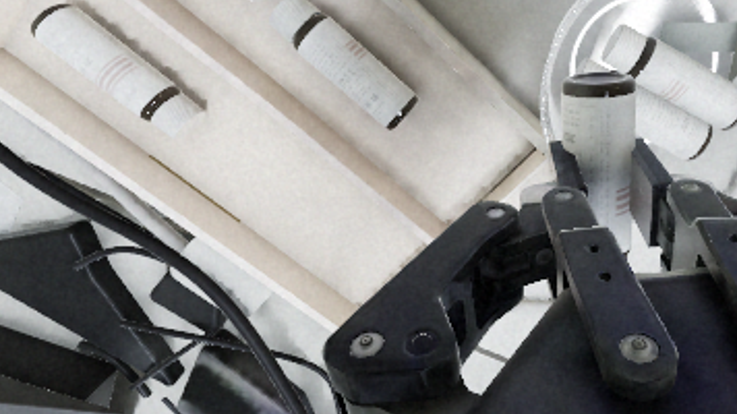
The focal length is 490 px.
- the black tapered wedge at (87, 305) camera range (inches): 15.2
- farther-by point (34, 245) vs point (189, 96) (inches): 2.3
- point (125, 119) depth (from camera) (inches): 13.1
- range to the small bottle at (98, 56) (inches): 11.5
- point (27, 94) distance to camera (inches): 12.6
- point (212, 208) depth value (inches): 13.3
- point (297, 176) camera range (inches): 12.5
